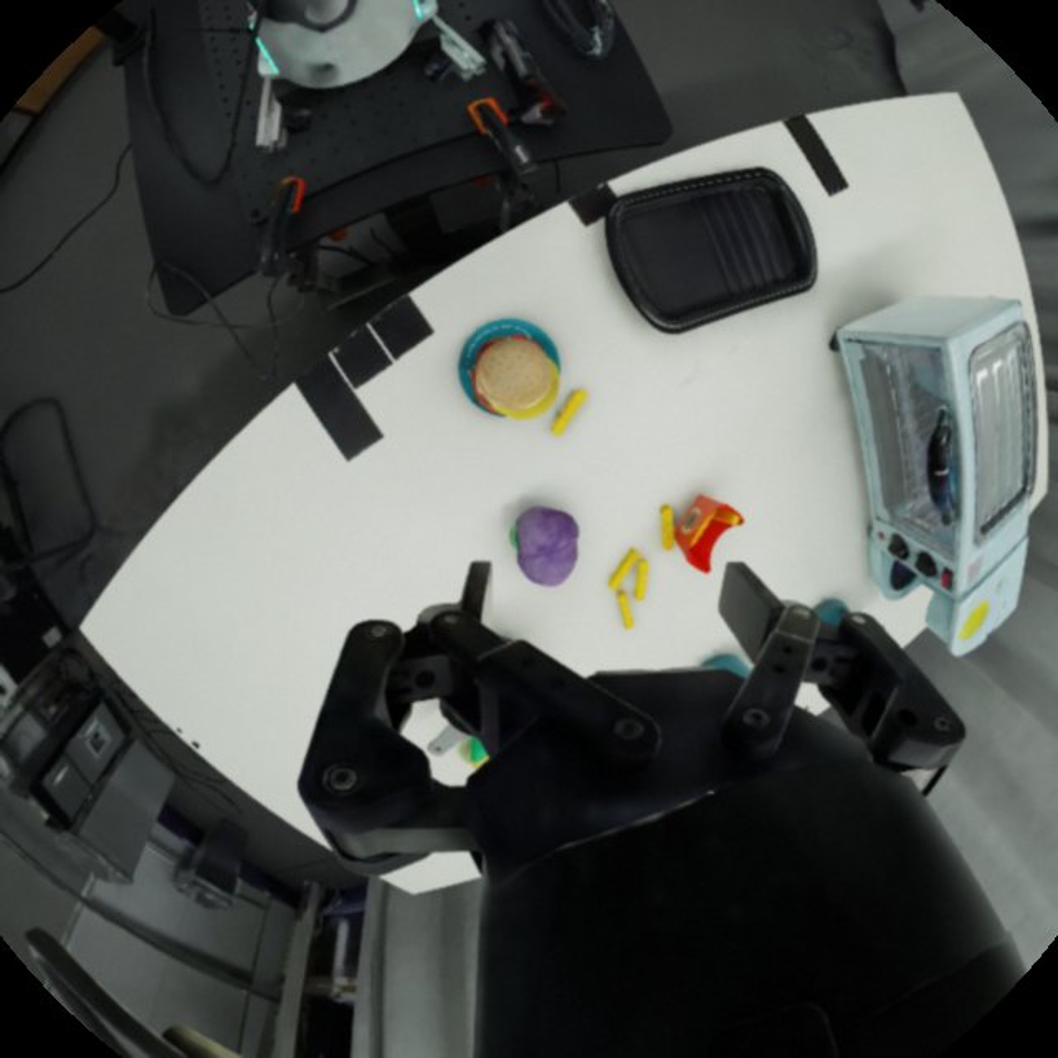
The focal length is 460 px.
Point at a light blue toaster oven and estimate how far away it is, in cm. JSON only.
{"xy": [916, 480], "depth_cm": 39.6}
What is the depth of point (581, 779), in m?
0.07
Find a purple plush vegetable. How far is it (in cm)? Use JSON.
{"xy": [548, 554], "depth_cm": 45.4}
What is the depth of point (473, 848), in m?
0.07
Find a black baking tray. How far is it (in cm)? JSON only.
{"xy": [673, 243], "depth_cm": 40.3}
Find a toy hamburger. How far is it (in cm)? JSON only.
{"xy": [523, 366], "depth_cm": 37.7}
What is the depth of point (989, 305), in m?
0.27
